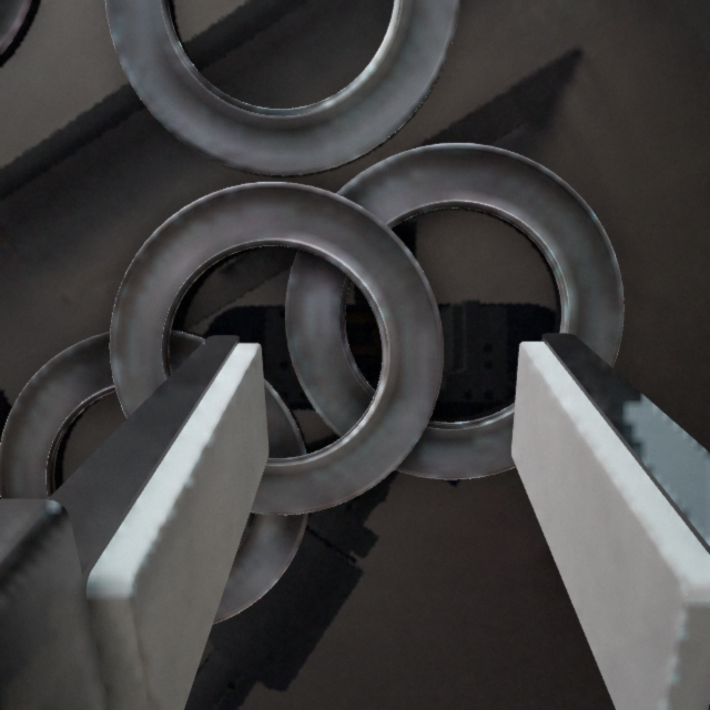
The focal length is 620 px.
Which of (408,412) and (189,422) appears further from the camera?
(408,412)

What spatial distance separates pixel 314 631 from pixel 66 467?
64mm

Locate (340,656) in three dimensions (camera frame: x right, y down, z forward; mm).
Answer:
(-3, 66, 136)

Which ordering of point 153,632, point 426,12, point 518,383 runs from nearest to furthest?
point 153,632 → point 518,383 → point 426,12

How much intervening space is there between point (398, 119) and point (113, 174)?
5.7cm

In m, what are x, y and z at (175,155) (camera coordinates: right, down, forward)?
(-0.035, -0.039, 0.122)

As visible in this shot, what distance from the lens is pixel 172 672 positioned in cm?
4.8

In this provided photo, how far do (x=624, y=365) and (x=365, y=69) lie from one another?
0.076 metres

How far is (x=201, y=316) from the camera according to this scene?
4.97 inches

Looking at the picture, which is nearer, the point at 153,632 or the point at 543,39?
the point at 153,632

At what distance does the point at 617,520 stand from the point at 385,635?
0.099m

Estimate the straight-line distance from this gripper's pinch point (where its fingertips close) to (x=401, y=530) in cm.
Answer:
5.4

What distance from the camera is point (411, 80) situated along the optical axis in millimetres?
117

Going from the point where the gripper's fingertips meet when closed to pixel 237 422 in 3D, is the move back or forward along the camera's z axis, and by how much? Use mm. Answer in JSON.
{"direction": "back", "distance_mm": 17}

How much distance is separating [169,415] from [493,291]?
3.10 inches

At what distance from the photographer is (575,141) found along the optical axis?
118 mm

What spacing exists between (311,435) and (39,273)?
0.212ft

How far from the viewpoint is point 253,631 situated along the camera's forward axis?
136 millimetres

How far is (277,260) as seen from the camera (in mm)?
124

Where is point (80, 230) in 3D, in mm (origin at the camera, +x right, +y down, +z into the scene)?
(-55, -25, 125)

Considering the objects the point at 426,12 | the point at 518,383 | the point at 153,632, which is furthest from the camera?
the point at 426,12

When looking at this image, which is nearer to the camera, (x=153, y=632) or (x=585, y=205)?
(x=153, y=632)

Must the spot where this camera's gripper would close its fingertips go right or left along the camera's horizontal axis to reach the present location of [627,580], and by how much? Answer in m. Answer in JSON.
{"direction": "right", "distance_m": 0.016}

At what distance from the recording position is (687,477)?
49mm

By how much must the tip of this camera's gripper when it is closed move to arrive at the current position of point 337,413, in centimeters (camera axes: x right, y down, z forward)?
(-0.8, 0.6, 3.9)

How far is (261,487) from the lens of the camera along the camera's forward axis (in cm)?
12.7

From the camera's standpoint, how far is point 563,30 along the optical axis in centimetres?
11.6
